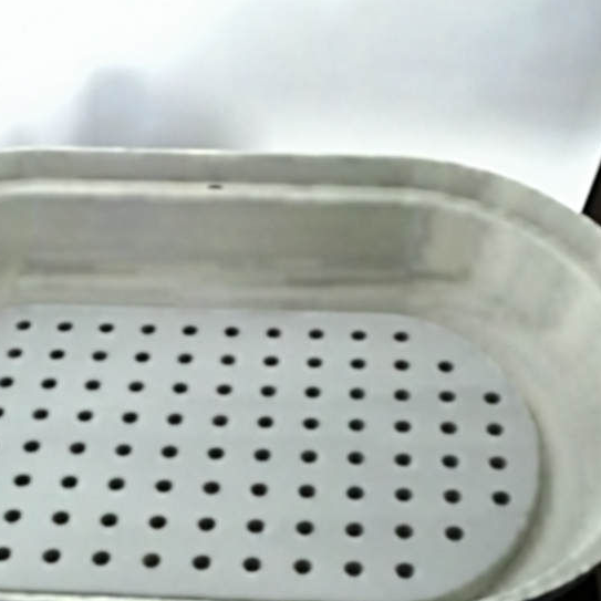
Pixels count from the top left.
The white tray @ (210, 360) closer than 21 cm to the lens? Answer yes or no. No.
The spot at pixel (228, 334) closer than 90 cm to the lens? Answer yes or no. Yes.
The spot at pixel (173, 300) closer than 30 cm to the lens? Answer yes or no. No.
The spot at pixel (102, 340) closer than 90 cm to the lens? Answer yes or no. Yes.
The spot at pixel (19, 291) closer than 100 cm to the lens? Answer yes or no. Yes.
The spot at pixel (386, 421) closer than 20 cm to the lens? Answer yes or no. No.
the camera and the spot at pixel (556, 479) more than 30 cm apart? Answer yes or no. Yes.
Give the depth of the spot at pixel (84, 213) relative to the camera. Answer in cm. 50.7 cm.
